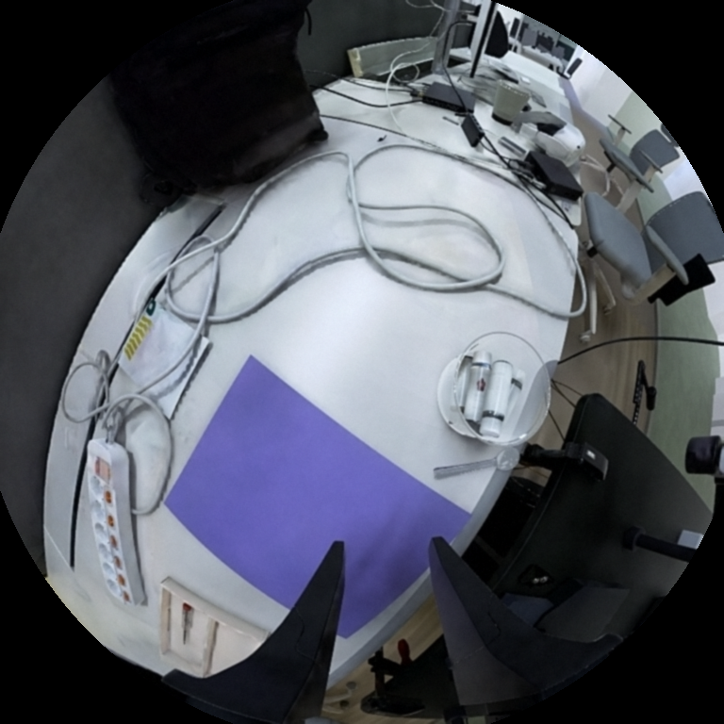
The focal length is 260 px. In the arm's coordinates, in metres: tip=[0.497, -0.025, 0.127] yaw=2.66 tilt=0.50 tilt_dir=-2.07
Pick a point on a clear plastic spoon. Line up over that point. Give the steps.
Clear plastic spoon: pixel (511, 453)
Where the gripper would land: (369, 463)
Error right in the picture ≈ 0.179 m
Error up in the picture ≈ -0.003 m
Picture right, in the arm's axes = (cos(yaw), sin(yaw)) = (cos(2.66), sin(2.66)) = (-0.886, 0.463)
Picture up, in the arm's axes = (-sin(yaw), cos(yaw)) = (-0.463, -0.886)
Move = error right × picture right + error up × picture up = 0.179 × (-0.886, 0.463) + (-0.003) × (-0.463, -0.886) = (-0.157, 0.086) m
Goal = tip + move = (0.497, -0.025) + (-0.157, 0.086) = (0.340, 0.061) m
Length of the move = √((-0.157)² + 0.086²) = 0.179 m
Lined up before the move (within 0.02 m)? 0.179 ≥ 0.02, so no
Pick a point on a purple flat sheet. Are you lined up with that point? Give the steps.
Purple flat sheet: pixel (312, 468)
Where the gripper would land: (369, 463)
Error right in the picture ≈ -0.065 m
Error up in the picture ≈ -0.008 m
Picture right, in the arm's axes = (cos(yaw), sin(yaw)) = (cos(2.66), sin(2.66)) = (-0.886, 0.463)
Picture up, in the arm's axes = (-sin(yaw), cos(yaw)) = (-0.463, -0.886)
Move = error right × picture right + error up × picture up = -0.065 × (-0.886, 0.463) + (-0.008) × (-0.463, -0.886) = (0.061, -0.023) m
Goal = tip + move = (0.497, -0.025) + (0.061, -0.023) = (0.558, -0.048) m
Length of the move = √(0.061² + (-0.023)²) = 0.065 m
Lined up (within 0.02 m)? 0.065 ≥ 0.02, so no
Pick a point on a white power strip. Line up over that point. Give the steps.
White power strip: pixel (112, 487)
Where the gripper would land: (369, 463)
Error right in the picture ≈ -0.353 m
Error up in the picture ≈ -0.071 m
Picture right, in the arm's axes = (cos(yaw), sin(yaw)) = (cos(2.66), sin(2.66)) = (-0.886, 0.463)
Picture up, in the arm's axes = (-sin(yaw), cos(yaw)) = (-0.463, -0.886)
Move = error right × picture right + error up × picture up = -0.353 × (-0.886, 0.463) + (-0.071) × (-0.463, -0.886) = (0.346, -0.101) m
Goal = tip + move = (0.497, -0.025) + (0.346, -0.101) = (0.843, -0.126) m
Length of the move = √(0.346² + (-0.101)²) = 0.360 m
Lined up before the move (within 0.02 m)? 0.360 ≥ 0.02, so no
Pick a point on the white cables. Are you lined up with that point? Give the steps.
White cables: pixel (367, 245)
Where the gripper would land: (369, 463)
Error right in the picture ≈ -0.002 m
Error up in the picture ≈ 0.258 m
Picture right, in the arm's axes = (cos(yaw), sin(yaw)) = (cos(2.66), sin(2.66)) = (-0.886, 0.463)
Picture up, in the arm's axes = (-sin(yaw), cos(yaw)) = (-0.463, -0.886)
Move = error right × picture right + error up × picture up = -0.002 × (-0.886, 0.463) + 0.258 × (-0.463, -0.886) = (-0.118, -0.230) m
Goal = tip + move = (0.497, -0.025) + (-0.118, -0.230) = (0.379, -0.255) m
Length of the move = √((-0.118)² + (-0.230)²) = 0.259 m
Lined up (within 0.02 m)? 0.259 ≥ 0.02, so no
